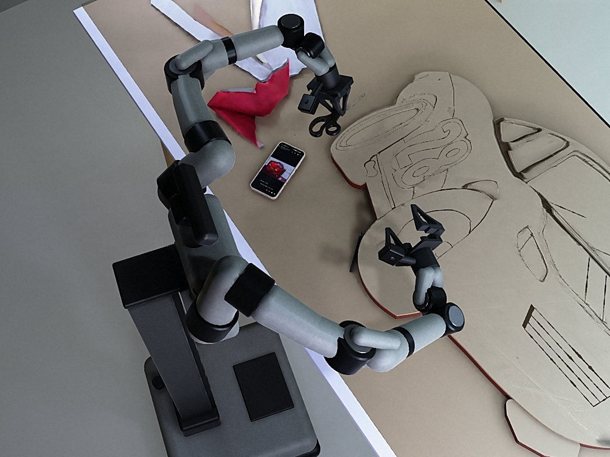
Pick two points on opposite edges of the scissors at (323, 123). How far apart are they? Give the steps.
True size ≈ 6.9 cm
Edges: (309, 125), (337, 122)
Size in pixels = √((337 - 309)² + (125 - 122)²) = 28 px
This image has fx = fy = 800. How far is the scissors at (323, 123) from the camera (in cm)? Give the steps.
Distance from the camera = focal length × true size / size in pixels = 800 × 6.9 / 28 = 197.1 cm
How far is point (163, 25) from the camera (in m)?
2.362
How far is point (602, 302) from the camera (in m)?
1.839
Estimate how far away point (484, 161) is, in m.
2.036
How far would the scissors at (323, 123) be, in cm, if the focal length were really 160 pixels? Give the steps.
Distance from the camera = focal length × true size / size in pixels = 160 × 6.9 / 28 = 39.4 cm
